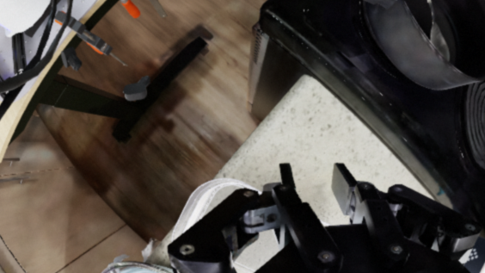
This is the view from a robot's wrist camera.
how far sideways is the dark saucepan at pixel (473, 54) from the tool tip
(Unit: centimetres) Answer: right by 27.0
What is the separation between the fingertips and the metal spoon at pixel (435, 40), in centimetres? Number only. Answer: 27.9
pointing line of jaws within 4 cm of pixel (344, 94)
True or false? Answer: false
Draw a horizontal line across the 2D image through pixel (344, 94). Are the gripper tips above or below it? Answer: below
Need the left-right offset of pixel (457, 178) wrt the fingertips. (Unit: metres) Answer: right by 0.260
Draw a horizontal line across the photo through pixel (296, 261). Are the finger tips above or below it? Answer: above
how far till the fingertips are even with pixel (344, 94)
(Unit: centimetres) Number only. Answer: 13.8
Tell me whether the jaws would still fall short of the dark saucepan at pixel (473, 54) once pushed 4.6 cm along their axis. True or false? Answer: true
